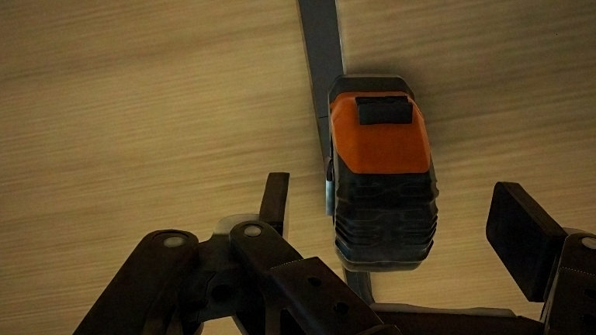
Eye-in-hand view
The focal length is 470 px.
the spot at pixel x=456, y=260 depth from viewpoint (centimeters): 24
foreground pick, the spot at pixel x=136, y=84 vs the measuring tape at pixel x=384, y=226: measuring tape at pixel x=384, y=226
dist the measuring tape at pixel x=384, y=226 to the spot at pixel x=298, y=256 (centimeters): 6
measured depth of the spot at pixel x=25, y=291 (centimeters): 26
